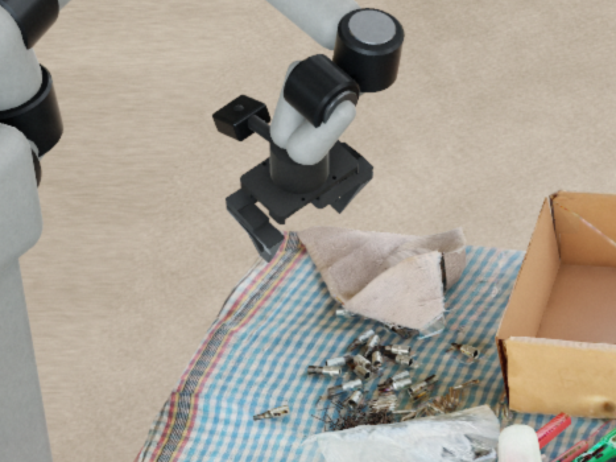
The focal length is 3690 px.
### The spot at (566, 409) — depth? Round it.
3.6 meters

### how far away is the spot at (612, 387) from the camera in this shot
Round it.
3.5 meters

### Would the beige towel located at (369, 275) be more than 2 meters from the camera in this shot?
yes

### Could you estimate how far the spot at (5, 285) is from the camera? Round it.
3.5 meters

